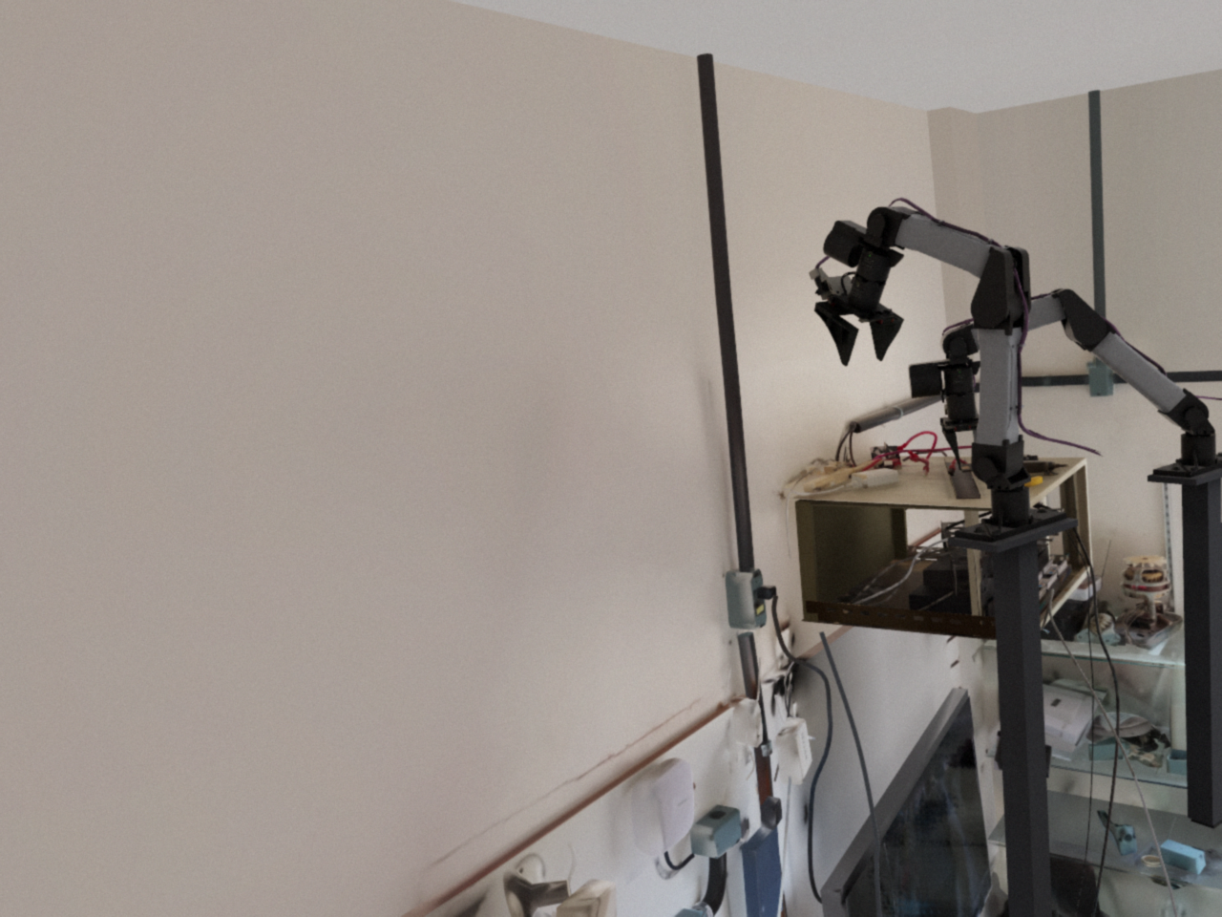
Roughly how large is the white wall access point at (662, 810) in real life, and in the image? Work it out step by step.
Actual size ≈ 14.7 cm
Edges: (662, 761), (662, 853)
Size in the image = 853 − 761 = 92 px
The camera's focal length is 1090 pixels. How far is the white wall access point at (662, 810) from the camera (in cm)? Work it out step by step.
Distance = focal length × actual size ÷ size in the image = 1090 × 14.7 ÷ 92 = 174.2 cm
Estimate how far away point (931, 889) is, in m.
2.595
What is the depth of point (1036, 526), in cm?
184.2
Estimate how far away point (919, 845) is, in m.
2.554
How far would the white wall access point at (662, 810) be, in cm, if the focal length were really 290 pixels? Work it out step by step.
Distance = focal length × actual size ÷ size in the image = 290 × 14.7 ÷ 92 = 46.3 cm
